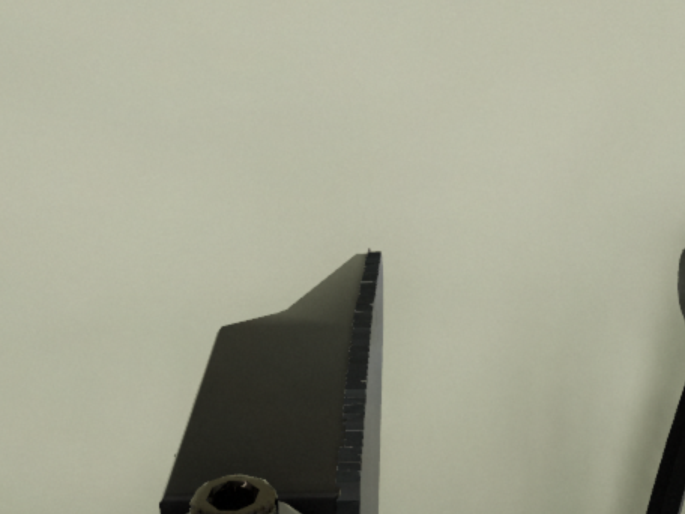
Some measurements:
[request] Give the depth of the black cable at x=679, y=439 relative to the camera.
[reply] Roughly 16.3 centimeters.
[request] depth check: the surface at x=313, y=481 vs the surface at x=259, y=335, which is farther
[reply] The surface at x=259, y=335 is the farther one.
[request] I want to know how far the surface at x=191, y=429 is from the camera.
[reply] It's 8.4 centimeters away.
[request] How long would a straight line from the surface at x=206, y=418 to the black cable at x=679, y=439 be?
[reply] Somewhere around 9.9 centimeters.
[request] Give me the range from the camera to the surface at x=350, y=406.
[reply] Maybe 8.6 centimeters.
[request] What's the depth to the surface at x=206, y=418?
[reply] Around 8.5 centimeters.
